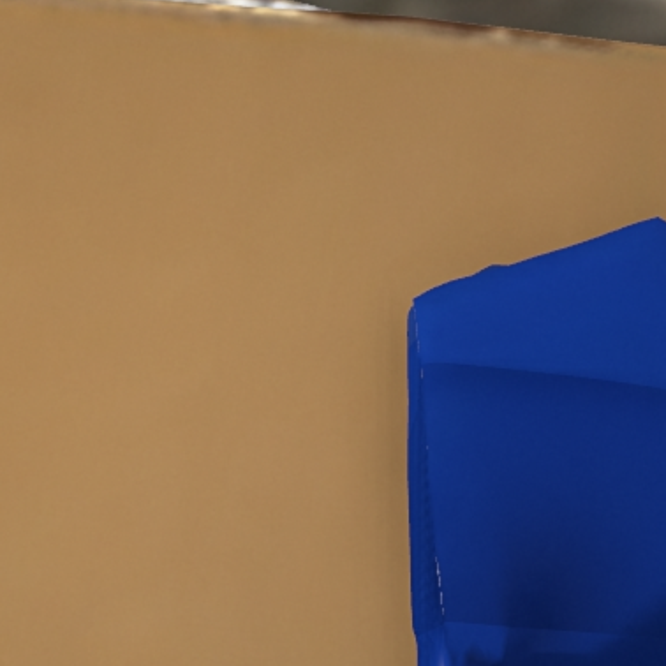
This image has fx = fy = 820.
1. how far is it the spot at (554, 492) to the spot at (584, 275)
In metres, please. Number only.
0.037
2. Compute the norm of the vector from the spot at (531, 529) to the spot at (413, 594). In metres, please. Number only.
0.041
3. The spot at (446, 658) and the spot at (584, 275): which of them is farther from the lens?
spot at (584, 275)
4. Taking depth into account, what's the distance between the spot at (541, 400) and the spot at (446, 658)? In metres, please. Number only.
0.045
